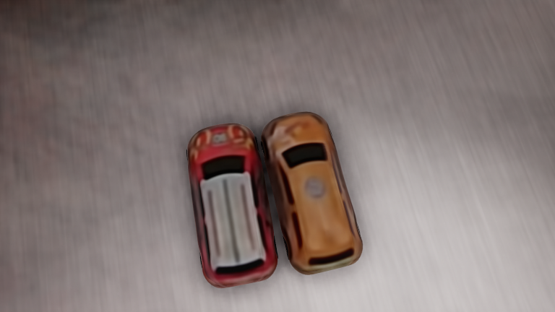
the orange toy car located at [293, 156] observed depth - 16.0 cm.
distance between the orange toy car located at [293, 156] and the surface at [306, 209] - 2.2 cm.
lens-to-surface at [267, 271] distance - 15.4 cm.
